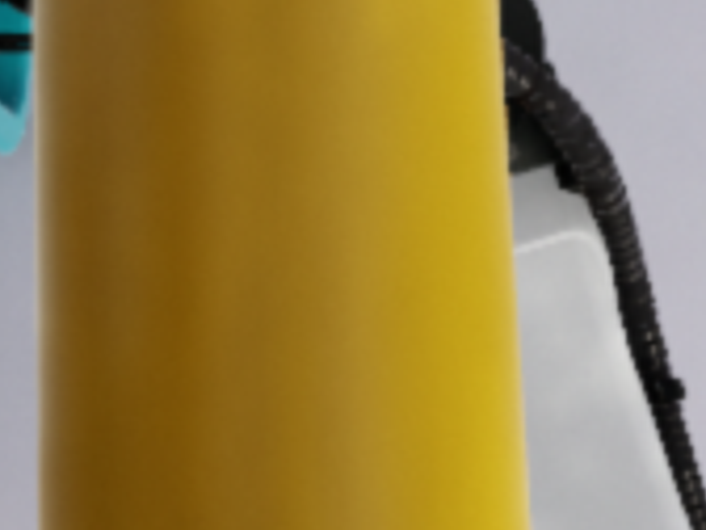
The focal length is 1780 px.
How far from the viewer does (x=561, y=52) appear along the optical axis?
72.6cm

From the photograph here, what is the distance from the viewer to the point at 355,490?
0.079 metres

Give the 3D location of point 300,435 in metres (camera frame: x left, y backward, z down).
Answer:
(0.002, -0.079, 0.008)

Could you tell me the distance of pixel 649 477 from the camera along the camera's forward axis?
1.355ft

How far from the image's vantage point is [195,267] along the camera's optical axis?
0.266ft

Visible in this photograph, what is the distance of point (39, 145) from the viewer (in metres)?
0.090

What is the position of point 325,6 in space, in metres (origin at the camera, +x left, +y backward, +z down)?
(0.001, -0.083, -0.012)

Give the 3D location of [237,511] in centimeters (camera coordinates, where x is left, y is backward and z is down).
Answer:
(0.5, -7.9, 1.1)

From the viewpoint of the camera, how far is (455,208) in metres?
0.085

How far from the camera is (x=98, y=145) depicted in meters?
0.085

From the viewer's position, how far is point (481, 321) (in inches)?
3.35

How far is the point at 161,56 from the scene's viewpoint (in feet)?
0.273
